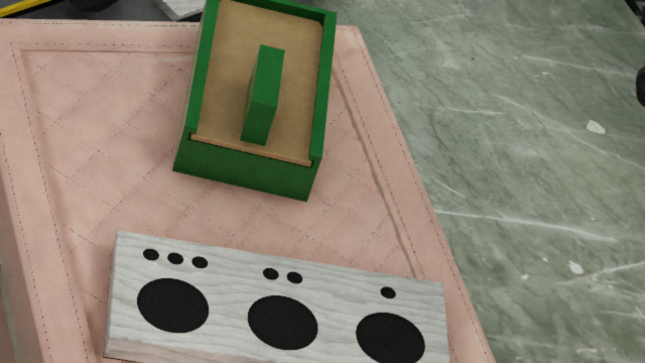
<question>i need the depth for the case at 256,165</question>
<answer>around 78.2cm</answer>
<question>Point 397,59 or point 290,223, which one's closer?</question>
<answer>point 290,223</answer>
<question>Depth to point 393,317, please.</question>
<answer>around 74.4cm</answer>
